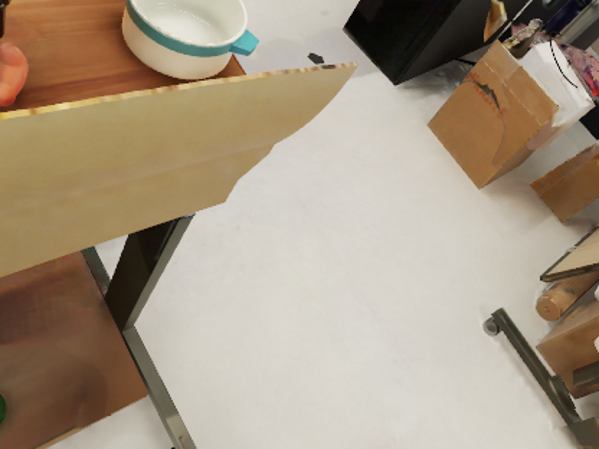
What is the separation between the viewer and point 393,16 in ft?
6.19

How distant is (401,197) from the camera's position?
1.74 meters

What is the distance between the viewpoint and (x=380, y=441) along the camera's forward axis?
4.346 feet

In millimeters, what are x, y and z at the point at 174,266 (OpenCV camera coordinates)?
(-284, 95, 1338)

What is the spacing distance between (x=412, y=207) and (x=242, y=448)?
34.40 inches

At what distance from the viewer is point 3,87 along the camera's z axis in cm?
49.5

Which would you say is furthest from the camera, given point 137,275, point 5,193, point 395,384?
point 395,384

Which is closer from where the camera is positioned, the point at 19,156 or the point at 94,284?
the point at 19,156

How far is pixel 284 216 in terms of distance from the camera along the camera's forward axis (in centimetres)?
153.1

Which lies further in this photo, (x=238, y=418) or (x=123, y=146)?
(x=238, y=418)

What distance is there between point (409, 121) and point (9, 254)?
1.61 meters

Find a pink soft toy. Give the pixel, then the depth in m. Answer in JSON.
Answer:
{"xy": [10, 64], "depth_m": 0.495}

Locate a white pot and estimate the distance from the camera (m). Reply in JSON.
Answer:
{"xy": [189, 30], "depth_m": 0.646}

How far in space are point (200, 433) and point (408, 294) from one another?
2.184ft

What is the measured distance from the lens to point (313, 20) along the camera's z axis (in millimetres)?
2017

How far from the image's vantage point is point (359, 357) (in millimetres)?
1409

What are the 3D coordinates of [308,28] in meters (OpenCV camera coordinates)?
(0.034, -0.702, 1.986)

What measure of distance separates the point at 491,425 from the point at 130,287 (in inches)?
38.99

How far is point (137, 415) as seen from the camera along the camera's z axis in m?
1.16
